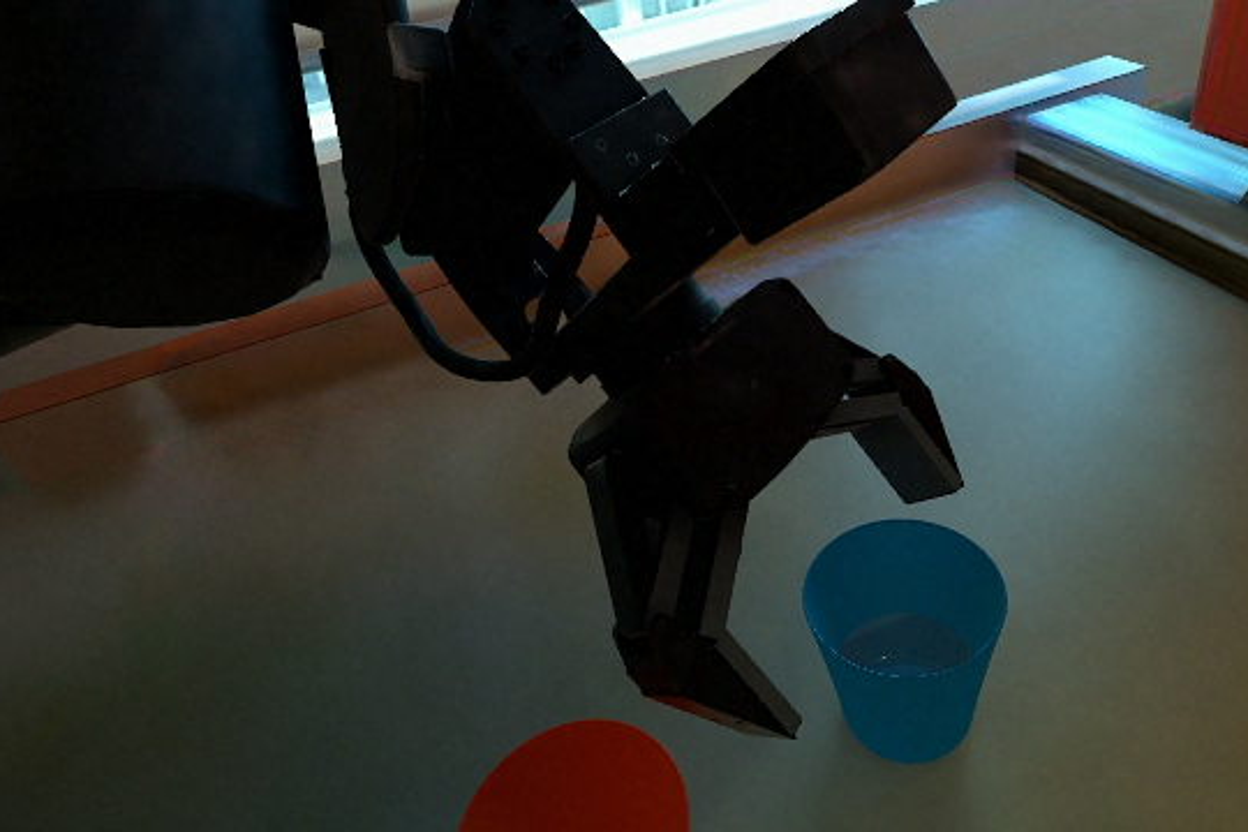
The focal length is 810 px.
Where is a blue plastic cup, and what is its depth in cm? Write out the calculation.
Location: (863, 606)
Edges: (859, 739), (930, 522)
Apparent size = sqrt((930 - 859)^2 + (739 - 522)^2) = 228 px
True size: about 9.8 cm
Distance from the camera = focal length * true size / apparent size = 810 * 9.8 / 228 = 34.8 cm
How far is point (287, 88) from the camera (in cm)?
20.5
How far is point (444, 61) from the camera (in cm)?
21.0
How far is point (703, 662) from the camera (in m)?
0.227
